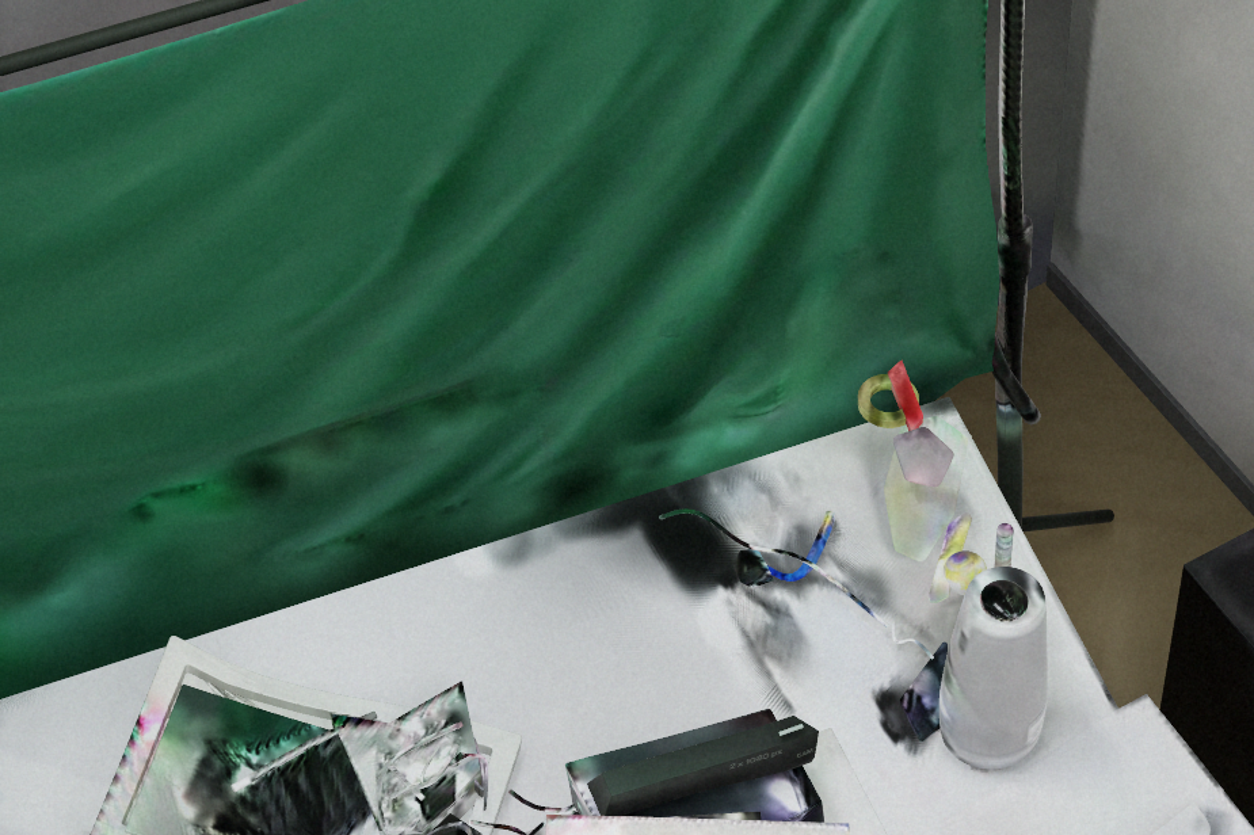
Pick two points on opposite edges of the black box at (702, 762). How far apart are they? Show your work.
True size ≈ 22.9 cm
Endpoints: (577, 759), (802, 766)
Apparent size = √((802 - 577)² + (766 - 759)²) = 225 px
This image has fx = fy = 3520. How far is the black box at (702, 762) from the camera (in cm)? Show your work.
Depth = focal length · true size / apparent size = 3520 · 22.9 / 225 = 358.3 cm
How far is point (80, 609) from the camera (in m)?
3.92
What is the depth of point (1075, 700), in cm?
381.7
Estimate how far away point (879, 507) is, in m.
3.97
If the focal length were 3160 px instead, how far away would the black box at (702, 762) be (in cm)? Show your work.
Depth = focal length · true size / apparent size = 3160 · 22.9 / 225 = 321.6 cm
